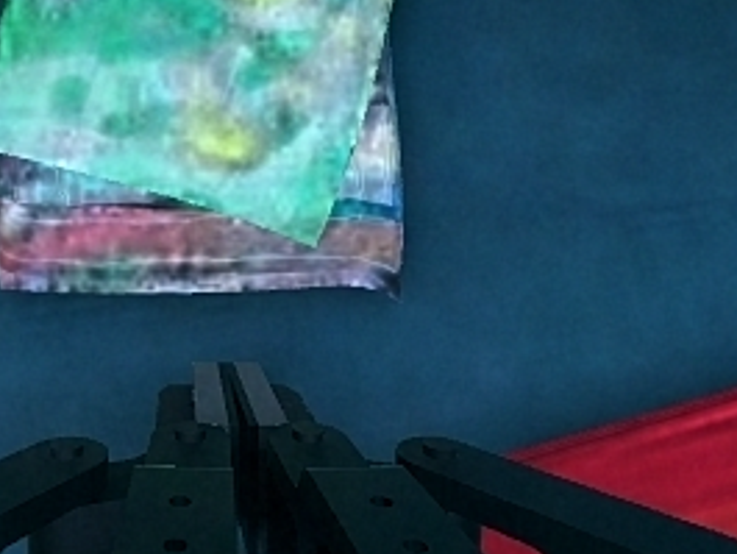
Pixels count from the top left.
is the spot at pixel x=310, y=438 closer than 21cm to the camera -> yes
From this vantage point, how far off is the spot at pixel x=660, y=101, in cm? Use a full sentence. -> Seen from the camera, the spot at pixel x=660, y=101 lies at a depth of 22cm.
Which of the spot at pixel x=54, y=357 and the spot at pixel x=507, y=26 is at the greater distance from the camera? Use a full sentence. -> From the camera's viewpoint, the farther of the spot at pixel x=54, y=357 and the spot at pixel x=507, y=26 is the spot at pixel x=507, y=26.
Estimate depth: the green sachet at pixel x=251, y=82. (Unit: cm) Use a full sentence. -> The green sachet at pixel x=251, y=82 is at a depth of 17cm.
How much distance lies between the spot at pixel x=70, y=296 and the green sachet at pixel x=251, y=82, point to point, in cm? Use a full sentence. -> From the spot at pixel x=70, y=296 to the green sachet at pixel x=251, y=82 it is 7cm.
Compute the depth of the spot at pixel x=104, y=1 in camera coordinates. (Unit: cm) Use a full sentence. -> The spot at pixel x=104, y=1 lies at roughly 16cm from the camera.
Estimate depth: the spot at pixel x=51, y=168. (Unit: cm) Use a full sentence. -> From the lens, the spot at pixel x=51, y=168 is about 17cm away.
how far between the spot at pixel x=660, y=101 and the spot at pixel x=507, y=26
(Unit: cm) Use a full sentence. -> The distance of the spot at pixel x=660, y=101 from the spot at pixel x=507, y=26 is about 4cm.
